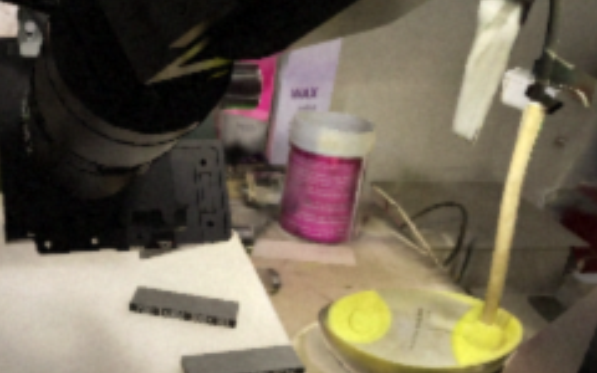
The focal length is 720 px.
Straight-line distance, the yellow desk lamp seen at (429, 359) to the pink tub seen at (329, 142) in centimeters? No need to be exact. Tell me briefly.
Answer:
28 cm
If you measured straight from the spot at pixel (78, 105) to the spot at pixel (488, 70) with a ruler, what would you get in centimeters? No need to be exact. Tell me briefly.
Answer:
Best guess: 52 cm.
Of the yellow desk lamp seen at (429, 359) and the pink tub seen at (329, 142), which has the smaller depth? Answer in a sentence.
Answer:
It looks like the yellow desk lamp is nearer.
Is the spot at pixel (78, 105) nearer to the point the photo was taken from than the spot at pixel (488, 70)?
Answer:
Yes
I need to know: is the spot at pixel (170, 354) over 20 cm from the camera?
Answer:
Yes
